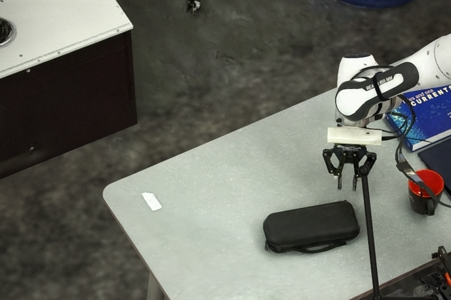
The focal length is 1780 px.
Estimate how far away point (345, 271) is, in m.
4.388
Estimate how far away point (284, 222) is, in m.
4.411
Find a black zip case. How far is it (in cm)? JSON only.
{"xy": [289, 227], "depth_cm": 440.1}
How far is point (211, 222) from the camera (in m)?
4.480
